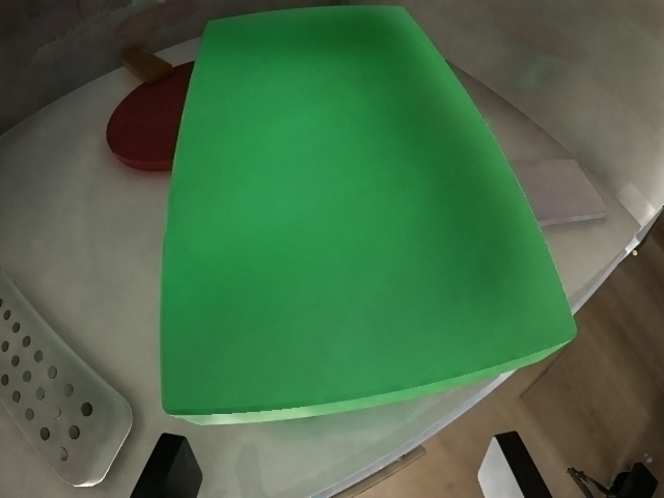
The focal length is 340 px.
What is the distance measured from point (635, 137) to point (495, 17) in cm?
14.7

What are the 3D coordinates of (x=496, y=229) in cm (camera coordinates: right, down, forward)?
(3.4, -0.4, 6.6)

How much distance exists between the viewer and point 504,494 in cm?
6.5

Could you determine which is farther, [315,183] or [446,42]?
[446,42]

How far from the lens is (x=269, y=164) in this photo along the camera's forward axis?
0.072 m

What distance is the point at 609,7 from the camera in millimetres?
127

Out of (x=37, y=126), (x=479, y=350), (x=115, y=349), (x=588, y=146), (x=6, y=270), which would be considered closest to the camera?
(x=479, y=350)

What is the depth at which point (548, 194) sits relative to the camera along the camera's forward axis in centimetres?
17.9

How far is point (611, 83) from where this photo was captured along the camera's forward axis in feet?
0.513

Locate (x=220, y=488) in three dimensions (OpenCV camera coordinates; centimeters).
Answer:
(-4.4, 9.4, 10.6)

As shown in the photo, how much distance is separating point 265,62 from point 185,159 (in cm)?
4.2

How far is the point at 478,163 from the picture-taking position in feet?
0.242

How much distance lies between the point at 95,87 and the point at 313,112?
1.191ft

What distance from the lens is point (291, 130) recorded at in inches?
3.03

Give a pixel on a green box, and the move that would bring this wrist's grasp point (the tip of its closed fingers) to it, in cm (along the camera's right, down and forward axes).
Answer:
[304, 135], offset (-0.9, -8.4, -1.8)

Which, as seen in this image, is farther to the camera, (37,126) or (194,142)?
(37,126)

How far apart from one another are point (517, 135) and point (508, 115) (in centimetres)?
2.7

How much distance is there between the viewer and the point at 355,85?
0.281 feet
